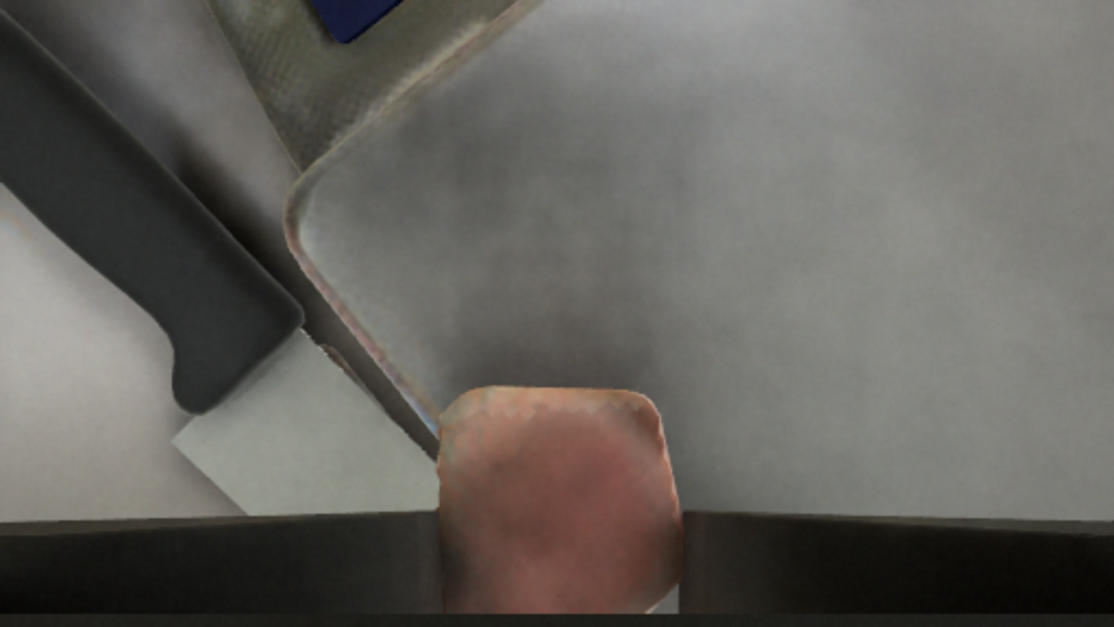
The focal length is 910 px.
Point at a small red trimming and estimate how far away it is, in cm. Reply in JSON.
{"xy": [542, 521], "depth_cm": 9.8}
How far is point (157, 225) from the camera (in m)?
0.212
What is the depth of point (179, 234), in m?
0.213
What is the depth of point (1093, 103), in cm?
12.1
